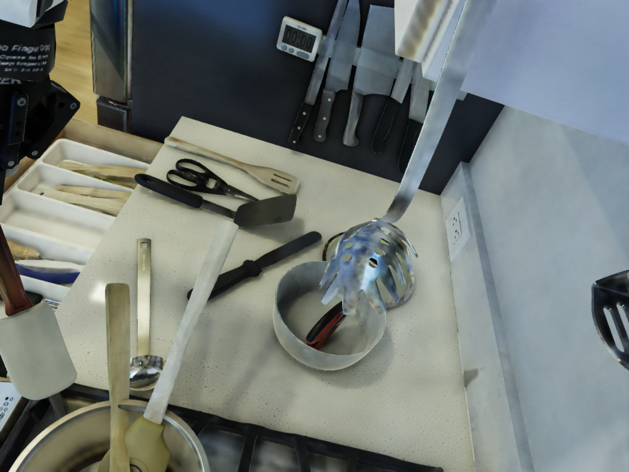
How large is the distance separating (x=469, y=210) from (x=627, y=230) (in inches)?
15.98

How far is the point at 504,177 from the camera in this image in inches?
34.78

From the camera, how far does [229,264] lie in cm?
81.2

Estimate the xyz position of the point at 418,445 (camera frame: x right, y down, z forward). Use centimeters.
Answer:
(14.8, 29.7, 67.8)

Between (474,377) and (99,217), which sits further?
(99,217)

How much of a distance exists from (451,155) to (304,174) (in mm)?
333

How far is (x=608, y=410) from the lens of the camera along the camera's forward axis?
502 millimetres

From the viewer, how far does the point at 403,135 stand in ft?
3.427

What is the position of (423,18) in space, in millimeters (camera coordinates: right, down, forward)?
(70, -140, 307)

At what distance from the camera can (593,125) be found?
1.068 feet

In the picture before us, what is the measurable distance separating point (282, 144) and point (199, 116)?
0.194 m

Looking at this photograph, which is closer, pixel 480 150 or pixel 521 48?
pixel 521 48

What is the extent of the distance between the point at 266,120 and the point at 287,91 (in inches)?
3.37

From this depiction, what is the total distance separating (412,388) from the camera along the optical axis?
29.19 inches

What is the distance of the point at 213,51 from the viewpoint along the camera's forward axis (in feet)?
3.161

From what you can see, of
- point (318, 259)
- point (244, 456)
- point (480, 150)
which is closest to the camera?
point (244, 456)

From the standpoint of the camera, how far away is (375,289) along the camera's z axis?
0.376 metres

